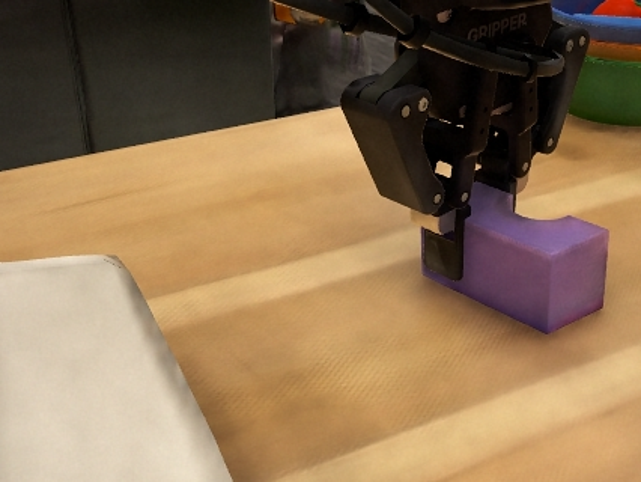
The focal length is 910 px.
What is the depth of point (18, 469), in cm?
22.5
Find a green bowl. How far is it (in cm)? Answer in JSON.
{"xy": [638, 104], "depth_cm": 57.0}
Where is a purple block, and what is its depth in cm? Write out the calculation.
Position in the image: (536, 276)
Endpoints: (496, 310), (529, 218)
Apparent size = sqrt((529 - 496)**2 + (310 - 218)**2) = 98 px
Real size ~ 4.3 cm
Depth = focal length * real size / apparent size = 910 * 4.3 / 98 = 39.9 cm
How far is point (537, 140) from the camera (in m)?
0.414
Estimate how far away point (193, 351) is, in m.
0.373
